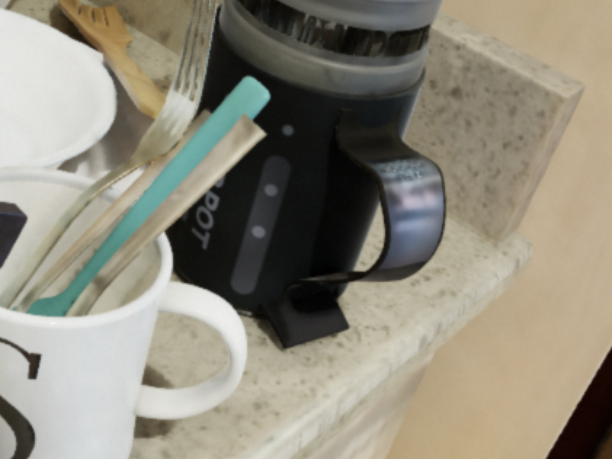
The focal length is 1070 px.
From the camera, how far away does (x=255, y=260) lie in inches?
20.26

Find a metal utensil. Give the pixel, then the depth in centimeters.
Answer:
(159, 144), 41.7 centimeters

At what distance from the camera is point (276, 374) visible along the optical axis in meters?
0.512

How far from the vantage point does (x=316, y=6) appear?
17.66 inches

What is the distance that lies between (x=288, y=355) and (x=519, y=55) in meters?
0.231

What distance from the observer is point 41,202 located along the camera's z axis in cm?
42.3

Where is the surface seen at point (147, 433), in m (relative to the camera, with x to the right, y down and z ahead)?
(-0.068, 0.088, 0.458)

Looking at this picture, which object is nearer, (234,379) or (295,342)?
(234,379)

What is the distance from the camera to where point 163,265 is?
1.279 ft

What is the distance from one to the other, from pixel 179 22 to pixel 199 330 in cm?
29.2

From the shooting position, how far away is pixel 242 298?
0.528m

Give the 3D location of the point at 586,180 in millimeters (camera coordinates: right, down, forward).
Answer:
(162, -28, 639)

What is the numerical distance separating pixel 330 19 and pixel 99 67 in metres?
0.195

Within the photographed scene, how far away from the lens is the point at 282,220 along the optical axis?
50.0cm

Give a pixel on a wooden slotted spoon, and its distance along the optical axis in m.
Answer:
(117, 35), 0.734 m

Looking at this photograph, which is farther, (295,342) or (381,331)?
(381,331)

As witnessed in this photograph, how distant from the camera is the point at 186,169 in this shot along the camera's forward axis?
0.399m

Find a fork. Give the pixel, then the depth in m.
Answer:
(167, 211), 0.387 m
